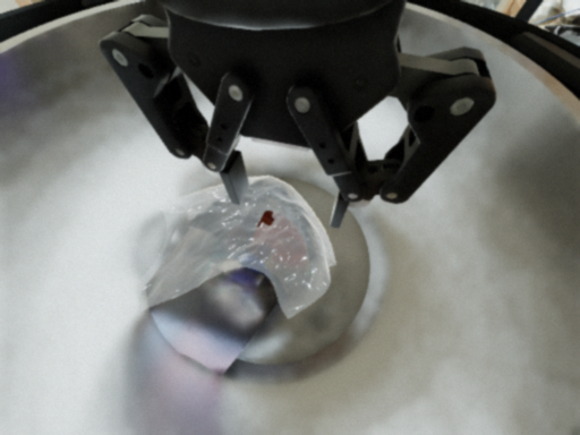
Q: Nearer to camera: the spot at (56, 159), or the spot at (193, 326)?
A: the spot at (56, 159)
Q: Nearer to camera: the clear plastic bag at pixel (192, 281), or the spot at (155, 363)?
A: the spot at (155, 363)
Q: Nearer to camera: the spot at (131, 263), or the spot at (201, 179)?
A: the spot at (131, 263)
